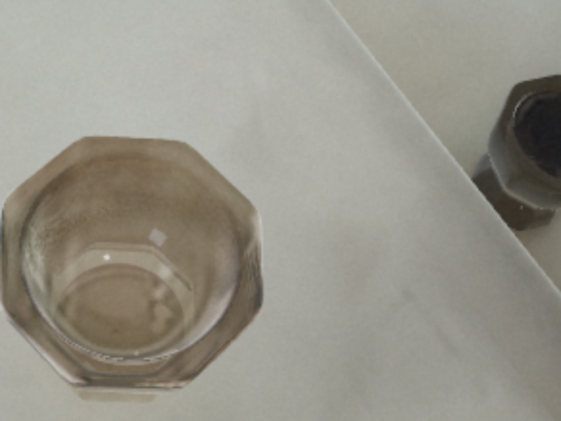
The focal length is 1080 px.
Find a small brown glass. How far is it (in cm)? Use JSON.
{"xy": [146, 304], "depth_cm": 15.5}
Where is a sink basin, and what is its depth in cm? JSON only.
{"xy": [419, 170], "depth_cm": 18.4}
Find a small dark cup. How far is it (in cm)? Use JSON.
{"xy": [550, 118], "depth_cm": 27.4}
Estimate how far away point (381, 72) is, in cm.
19.3
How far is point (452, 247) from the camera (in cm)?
17.9
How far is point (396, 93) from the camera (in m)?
0.19
